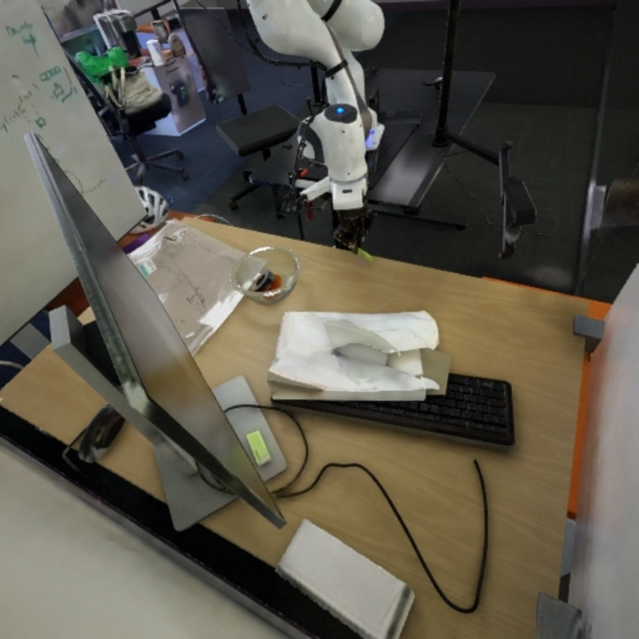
[request] For this image, is the clear glass bowl at x=292, y=266 less than 50 in away from the camera? Return a boolean.
[reply] true
[request] Depth of the black computer mouse at x=95, y=439 from the viewer (inches)?
[reply] Approximately 31 in.
[request] Guess how far the small white box at x=373, y=600 is from the lens. (in inches)
[reply] The depth is 21 in.
[request] Find the difference in distance from the camera, pixel x=232, y=548 versus the black computer monitor at x=162, y=395. (in inches)
[reply] 40 in.
[request] I want the one farther from the camera, the black keyboard at x=478, y=397 or pixel x=538, y=190.
[reply] Farther: pixel x=538, y=190
